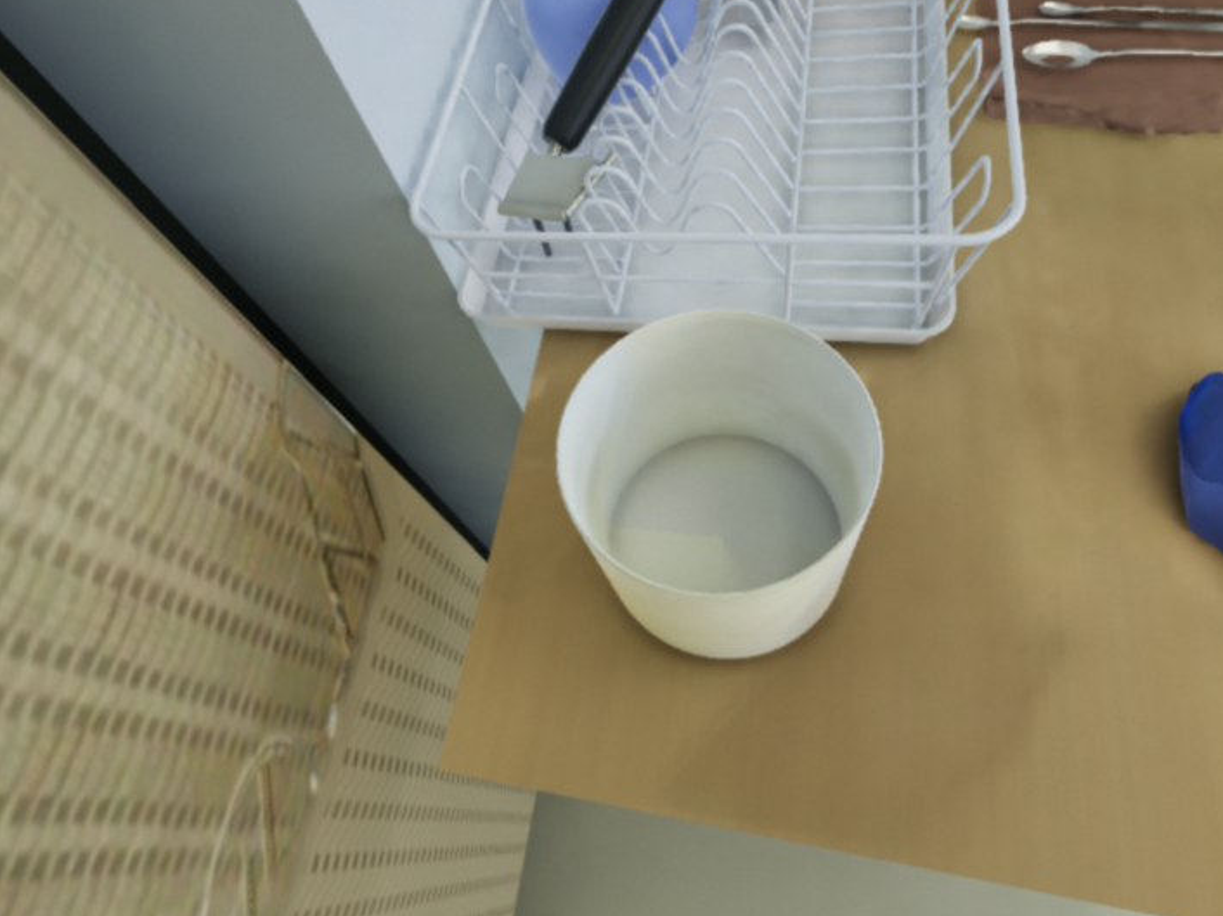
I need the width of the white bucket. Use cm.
roughly 13.2 cm
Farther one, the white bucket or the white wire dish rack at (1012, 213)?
the white bucket
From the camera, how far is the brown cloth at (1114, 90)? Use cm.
roughly 50.9 cm
